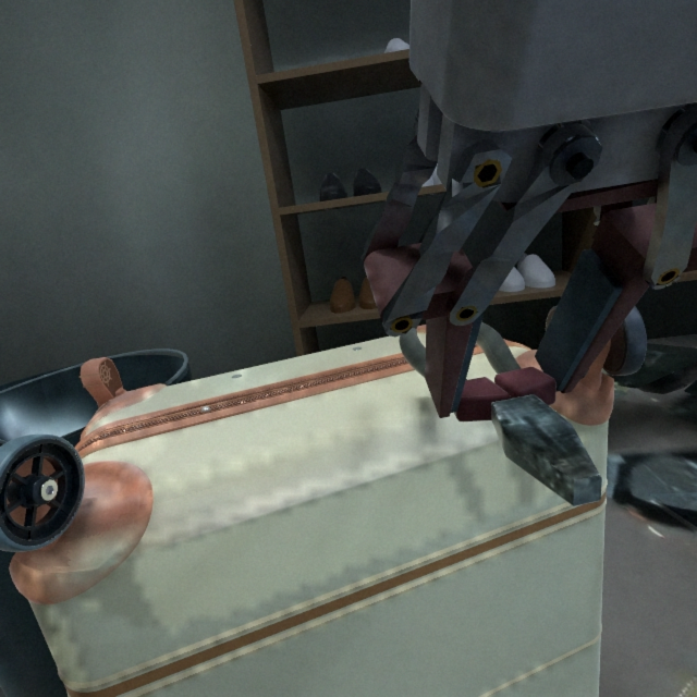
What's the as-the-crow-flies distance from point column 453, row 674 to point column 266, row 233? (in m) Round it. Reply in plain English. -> The real-world distance between point column 453, row 674 and point column 266, row 233 is approximately 1.6 m.
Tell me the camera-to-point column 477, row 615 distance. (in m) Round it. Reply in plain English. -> Point column 477, row 615 is at a depth of 0.3 m.
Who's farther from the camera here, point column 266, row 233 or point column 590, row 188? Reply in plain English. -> Of point column 266, row 233 and point column 590, row 188, the more distant from the viewpoint is point column 266, row 233.
